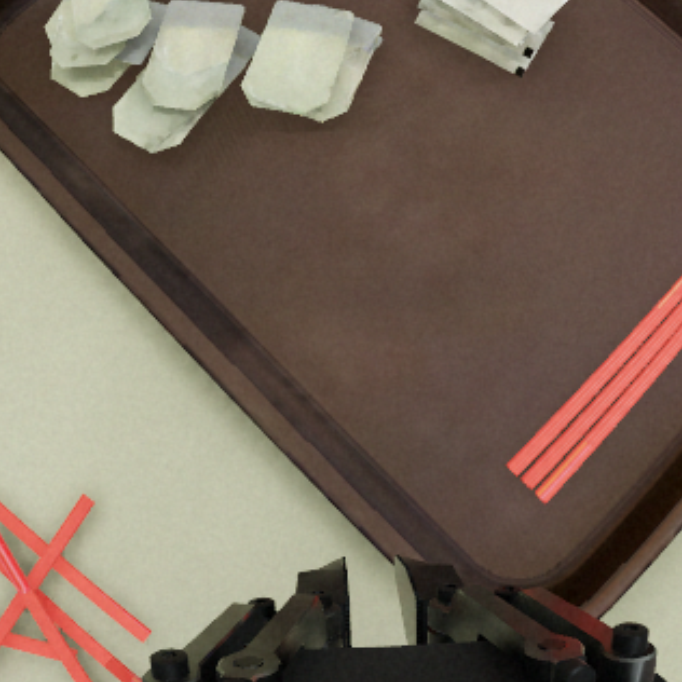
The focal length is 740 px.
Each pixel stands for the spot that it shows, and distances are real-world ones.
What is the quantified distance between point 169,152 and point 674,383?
0.244 metres

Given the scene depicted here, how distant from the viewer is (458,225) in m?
0.314

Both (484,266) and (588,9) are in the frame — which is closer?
(484,266)

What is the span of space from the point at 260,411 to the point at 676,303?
0.187 meters

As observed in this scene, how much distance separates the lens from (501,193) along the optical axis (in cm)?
31.8

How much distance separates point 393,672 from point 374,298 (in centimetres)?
19.9

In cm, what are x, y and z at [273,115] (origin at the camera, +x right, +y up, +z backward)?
(-3.0, 10.3, -32.6)

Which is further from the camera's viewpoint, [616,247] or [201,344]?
[616,247]

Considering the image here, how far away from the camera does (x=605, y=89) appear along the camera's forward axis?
1.093 ft

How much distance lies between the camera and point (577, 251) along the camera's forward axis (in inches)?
12.32

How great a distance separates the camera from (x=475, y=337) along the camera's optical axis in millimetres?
303

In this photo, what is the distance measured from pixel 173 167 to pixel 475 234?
135 mm

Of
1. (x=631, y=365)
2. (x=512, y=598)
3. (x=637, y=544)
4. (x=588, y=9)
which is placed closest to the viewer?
(x=512, y=598)

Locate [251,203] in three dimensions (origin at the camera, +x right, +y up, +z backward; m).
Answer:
(-0.038, 0.060, -0.315)

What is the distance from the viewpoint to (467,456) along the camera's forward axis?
29.2 centimetres

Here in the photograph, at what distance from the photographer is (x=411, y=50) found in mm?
335

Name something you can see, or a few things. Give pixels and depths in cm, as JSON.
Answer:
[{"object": "sugar sachet", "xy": [503, 29], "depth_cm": 30.7}, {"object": "tea bag", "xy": [296, 29], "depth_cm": 31.7}]

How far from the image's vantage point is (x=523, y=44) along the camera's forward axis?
31.9 centimetres
